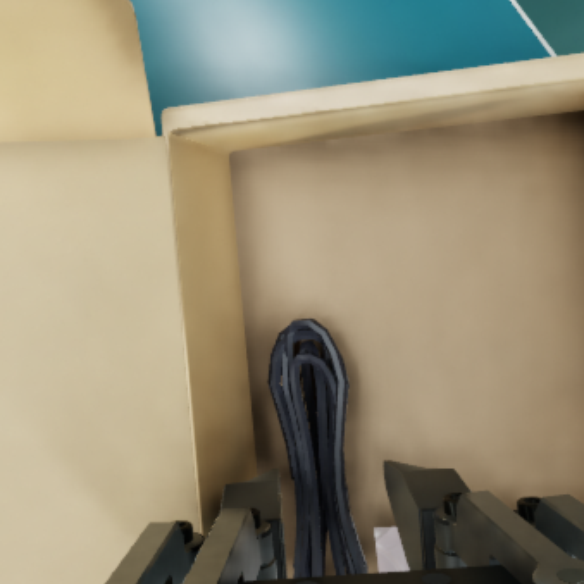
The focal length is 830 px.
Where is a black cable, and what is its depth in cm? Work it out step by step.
Pixel: (319, 462)
Edge pixels: (302, 318), (325, 551)
Apparent span = √((325 − 302)² + (551 − 318)²) = 234 px
Real span ≈ 6.3 cm
Distance from the camera = focal length × real span ÷ apparent span = 830 × 6.3 ÷ 234 = 22.3 cm
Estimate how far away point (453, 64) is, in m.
0.223
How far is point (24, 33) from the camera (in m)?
0.140
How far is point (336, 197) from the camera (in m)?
0.227
